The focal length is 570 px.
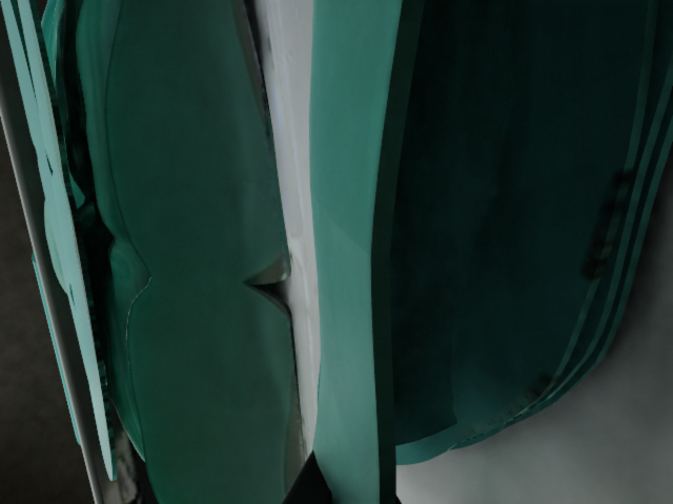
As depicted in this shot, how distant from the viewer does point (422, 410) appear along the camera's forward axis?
0.378 feet

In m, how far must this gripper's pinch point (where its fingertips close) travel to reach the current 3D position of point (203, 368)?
0.111

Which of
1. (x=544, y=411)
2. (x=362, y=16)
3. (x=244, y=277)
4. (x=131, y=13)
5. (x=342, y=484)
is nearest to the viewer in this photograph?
(x=362, y=16)

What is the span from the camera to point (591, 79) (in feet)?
0.232

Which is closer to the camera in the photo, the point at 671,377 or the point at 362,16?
the point at 362,16

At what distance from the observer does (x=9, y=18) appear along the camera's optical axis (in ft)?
0.892

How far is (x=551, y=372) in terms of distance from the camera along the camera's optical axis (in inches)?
3.42

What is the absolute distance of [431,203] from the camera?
3.91 inches

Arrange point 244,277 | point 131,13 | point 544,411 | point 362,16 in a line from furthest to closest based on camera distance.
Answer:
point 244,277 > point 131,13 > point 544,411 > point 362,16

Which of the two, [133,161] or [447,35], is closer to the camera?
[447,35]

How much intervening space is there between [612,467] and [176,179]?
15.0 cm

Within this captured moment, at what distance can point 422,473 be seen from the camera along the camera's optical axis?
143mm

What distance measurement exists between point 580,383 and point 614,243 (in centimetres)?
2.9

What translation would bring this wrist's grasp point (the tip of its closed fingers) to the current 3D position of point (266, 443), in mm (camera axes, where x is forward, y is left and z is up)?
(108, 28, -32)

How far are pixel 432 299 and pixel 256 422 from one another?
0.132 metres

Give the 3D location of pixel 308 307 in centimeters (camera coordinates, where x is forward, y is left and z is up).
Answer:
(18.4, 0.9, -1.8)

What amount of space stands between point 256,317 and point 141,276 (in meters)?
0.044

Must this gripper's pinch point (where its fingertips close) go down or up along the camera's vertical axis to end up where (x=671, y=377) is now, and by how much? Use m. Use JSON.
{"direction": "up", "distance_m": 0.024}

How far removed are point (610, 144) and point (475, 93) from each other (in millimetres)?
23

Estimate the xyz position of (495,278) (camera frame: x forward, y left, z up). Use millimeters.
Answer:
(93, -26, -4)

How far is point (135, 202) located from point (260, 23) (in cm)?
7.0

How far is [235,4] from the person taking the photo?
17.0 cm

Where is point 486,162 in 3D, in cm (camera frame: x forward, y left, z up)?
(8.8, -2.3, 1.4)

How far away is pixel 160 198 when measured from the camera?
0.190m

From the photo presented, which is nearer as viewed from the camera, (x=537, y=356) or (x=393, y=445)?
(x=393, y=445)

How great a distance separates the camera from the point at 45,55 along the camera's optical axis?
186mm

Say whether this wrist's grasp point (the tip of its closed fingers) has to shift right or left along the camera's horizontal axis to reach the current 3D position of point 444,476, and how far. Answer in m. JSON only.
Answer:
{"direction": "right", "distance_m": 0.025}
